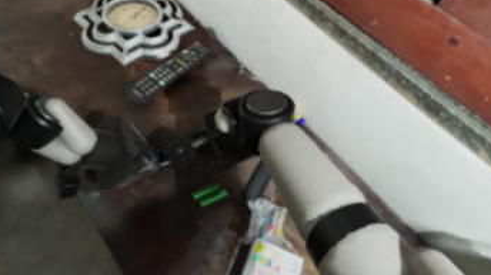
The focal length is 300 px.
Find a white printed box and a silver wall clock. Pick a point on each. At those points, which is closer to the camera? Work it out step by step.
White printed box: at (267, 260), depth ≈ 46.7 cm
Silver wall clock: at (129, 17), depth ≈ 72.7 cm
Comparison: 46.7 < 72.7
Answer: white printed box
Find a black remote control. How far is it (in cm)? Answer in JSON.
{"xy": [173, 73], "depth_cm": 64.9}
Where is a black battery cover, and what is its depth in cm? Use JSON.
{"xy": [256, 184], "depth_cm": 56.3}
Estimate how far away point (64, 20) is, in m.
0.71
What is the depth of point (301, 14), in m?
0.52
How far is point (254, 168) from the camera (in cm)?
59.4
